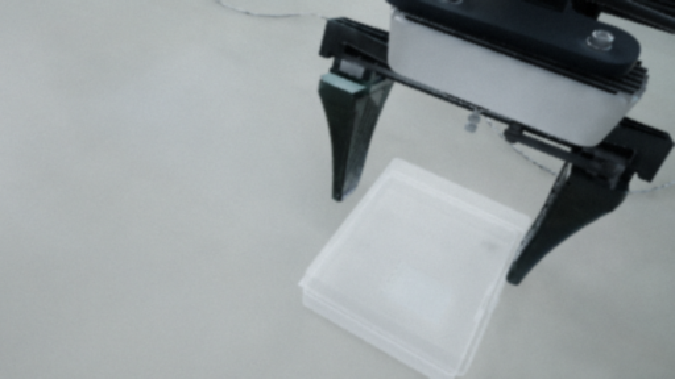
3D dist the clear case at x=439, y=286 to pixel x=208, y=216 (mm): 144
nearest pick (the clear case at x=439, y=286, pixel x=613, y=171): pixel x=613, y=171
range to pixel x=208, y=216 (mm): 312
camera proximity pixel x=124, y=207 vs pixel x=144, y=75: pixel x=124, y=207
pixel x=230, y=273/pixel x=553, y=246 farther from lens: pixel x=230, y=273
pixel x=121, y=70 z-depth (mm): 406
Euclidean distance pixel x=553, y=246 to pixel x=613, y=171 (mm): 44
